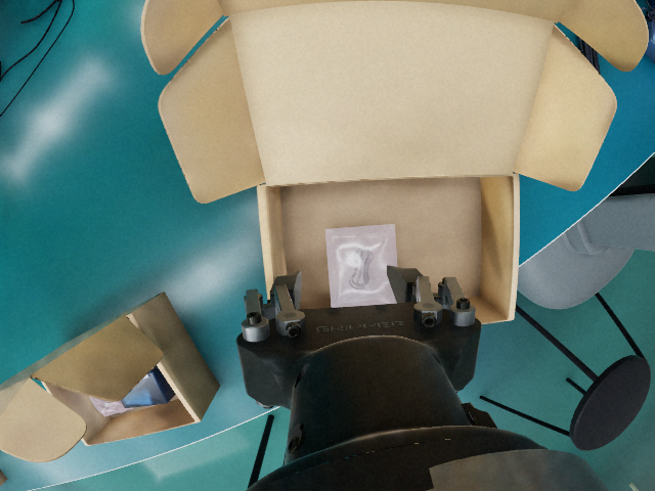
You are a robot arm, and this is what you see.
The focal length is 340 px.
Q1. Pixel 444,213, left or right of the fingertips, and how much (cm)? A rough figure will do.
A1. From here, 8 cm to the right.

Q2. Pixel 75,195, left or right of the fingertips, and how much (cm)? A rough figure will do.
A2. From here, 25 cm to the left.

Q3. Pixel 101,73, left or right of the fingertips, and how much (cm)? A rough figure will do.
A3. From here, 22 cm to the left.

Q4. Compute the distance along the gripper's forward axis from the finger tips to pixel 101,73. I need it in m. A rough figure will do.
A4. 0.04 m more.

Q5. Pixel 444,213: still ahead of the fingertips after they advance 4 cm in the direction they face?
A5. no

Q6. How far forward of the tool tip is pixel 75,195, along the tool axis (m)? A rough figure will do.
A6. About 0.04 m, forward only.

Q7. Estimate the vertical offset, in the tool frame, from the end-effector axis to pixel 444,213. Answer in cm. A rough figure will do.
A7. You'd move 4 cm up.

